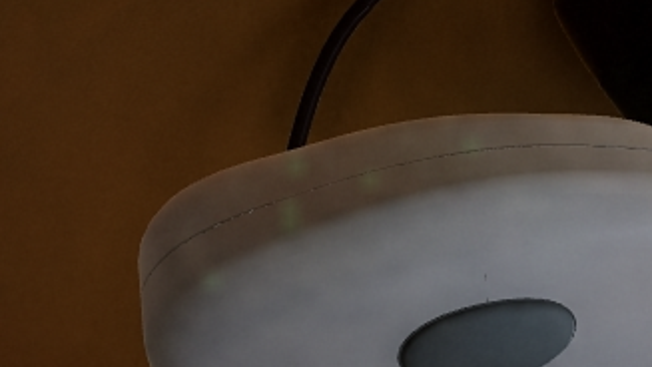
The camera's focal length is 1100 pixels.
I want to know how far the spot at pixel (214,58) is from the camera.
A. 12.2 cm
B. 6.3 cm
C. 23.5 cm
C
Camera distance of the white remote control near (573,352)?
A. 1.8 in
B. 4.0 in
B
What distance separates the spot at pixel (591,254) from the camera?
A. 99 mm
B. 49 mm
A
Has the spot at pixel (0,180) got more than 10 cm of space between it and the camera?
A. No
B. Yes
B
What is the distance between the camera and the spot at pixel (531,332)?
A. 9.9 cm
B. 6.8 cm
A
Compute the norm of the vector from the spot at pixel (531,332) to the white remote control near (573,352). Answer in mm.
6 mm
